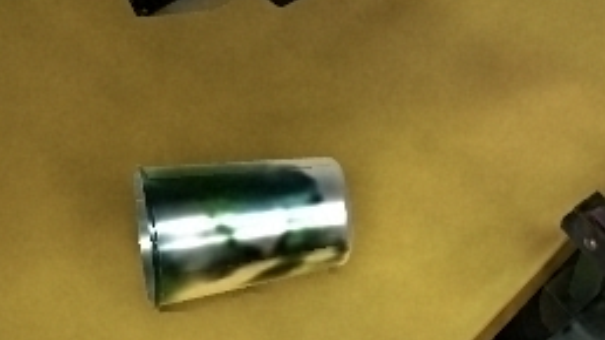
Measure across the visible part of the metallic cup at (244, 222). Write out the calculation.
Physical size: about 5.6 cm
Edges: (238, 162), (252, 285)
Size in pixels = sqrt((252 - 238)^2 + (285 - 162)^2) = 124 px
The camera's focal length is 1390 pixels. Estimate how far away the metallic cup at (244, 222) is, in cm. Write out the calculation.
Distance = focal length * physical size / size in pixels = 1390 * 5.6 / 124 = 62.8 cm
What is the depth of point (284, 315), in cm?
65.4
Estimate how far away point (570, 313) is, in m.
0.69
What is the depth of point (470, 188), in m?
0.71
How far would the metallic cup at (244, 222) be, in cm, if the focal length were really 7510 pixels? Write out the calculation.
Distance = focal length * physical size / size in pixels = 7510 * 5.6 / 124 = 339.2 cm
